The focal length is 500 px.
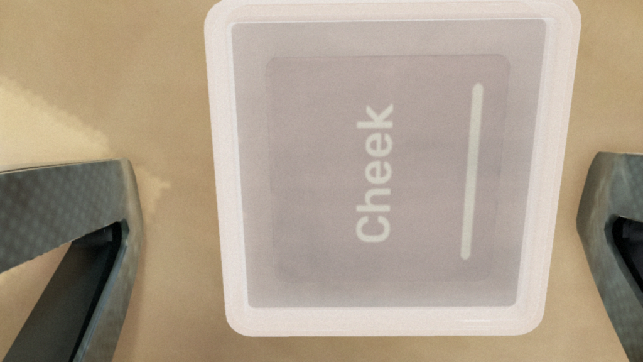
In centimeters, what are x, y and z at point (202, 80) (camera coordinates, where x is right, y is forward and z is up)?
(-2.0, 8.3, 1.7)

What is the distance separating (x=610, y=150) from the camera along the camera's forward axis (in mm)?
85

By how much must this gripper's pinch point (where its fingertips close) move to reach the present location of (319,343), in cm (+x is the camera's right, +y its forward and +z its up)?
(-0.8, 1.6, -2.8)

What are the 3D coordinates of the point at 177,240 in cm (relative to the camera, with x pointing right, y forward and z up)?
(-2.6, 9.1, -1.1)

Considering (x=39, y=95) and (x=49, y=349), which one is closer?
(x=49, y=349)

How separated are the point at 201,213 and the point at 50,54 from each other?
0.036 meters

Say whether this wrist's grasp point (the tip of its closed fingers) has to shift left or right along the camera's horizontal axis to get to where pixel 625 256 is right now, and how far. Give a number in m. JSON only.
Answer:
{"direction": "right", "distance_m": 0.037}

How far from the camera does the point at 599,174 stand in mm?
77

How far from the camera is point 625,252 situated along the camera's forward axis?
7.2 centimetres

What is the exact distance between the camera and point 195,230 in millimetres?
90

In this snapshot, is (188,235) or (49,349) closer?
(49,349)

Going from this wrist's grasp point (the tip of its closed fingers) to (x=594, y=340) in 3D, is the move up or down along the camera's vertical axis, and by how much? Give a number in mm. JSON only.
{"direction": "down", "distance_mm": 27}

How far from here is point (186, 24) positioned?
0.080 m

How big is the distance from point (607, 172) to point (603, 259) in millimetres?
13

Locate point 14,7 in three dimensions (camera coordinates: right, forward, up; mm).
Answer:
(-49, 80, 28)

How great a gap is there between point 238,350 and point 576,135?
0.074 m

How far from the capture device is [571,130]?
0.084m

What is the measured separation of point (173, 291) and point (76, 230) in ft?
0.132

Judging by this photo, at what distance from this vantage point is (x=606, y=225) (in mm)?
73

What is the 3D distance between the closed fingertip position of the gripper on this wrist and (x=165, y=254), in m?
0.039

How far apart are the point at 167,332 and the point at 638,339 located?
3.11 inches

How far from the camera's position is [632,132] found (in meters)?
0.084

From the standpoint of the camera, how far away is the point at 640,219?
6.5cm

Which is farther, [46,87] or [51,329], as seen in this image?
[46,87]
